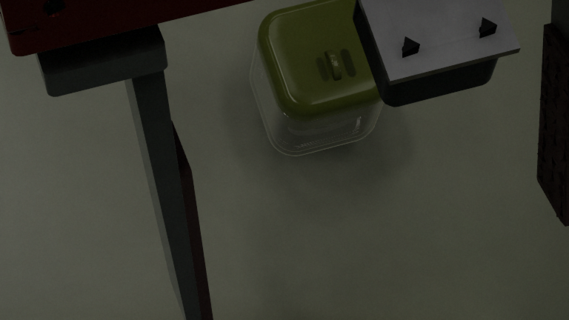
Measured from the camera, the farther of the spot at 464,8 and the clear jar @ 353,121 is the clear jar @ 353,121.
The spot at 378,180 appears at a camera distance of 64.1 cm.
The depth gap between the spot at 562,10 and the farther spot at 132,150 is 22.0 cm.
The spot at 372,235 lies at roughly 63.3 cm from the camera.
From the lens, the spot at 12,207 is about 62.3 cm away.
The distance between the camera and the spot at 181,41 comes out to 65.3 cm.
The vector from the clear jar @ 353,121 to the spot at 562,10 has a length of 20.8 cm.
